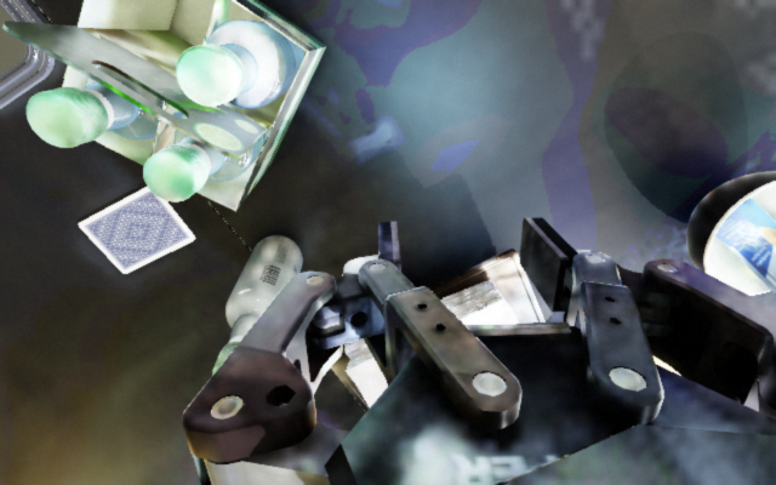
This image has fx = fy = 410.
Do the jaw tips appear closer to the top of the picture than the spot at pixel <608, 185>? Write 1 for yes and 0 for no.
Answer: 0
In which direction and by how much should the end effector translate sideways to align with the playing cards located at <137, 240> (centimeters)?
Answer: left 26.6
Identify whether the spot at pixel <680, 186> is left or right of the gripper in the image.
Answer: right
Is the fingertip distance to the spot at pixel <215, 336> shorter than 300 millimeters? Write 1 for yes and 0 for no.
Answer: 0
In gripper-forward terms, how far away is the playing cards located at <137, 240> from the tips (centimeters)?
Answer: 20.5
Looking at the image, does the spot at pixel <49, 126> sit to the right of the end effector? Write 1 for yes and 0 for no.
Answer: 0
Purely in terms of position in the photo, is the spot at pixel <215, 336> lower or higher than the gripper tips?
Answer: lower
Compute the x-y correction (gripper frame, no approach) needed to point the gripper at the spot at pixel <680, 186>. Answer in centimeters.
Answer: right 25.9, then down 4.5
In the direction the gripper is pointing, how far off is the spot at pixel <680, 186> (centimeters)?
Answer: 22.1
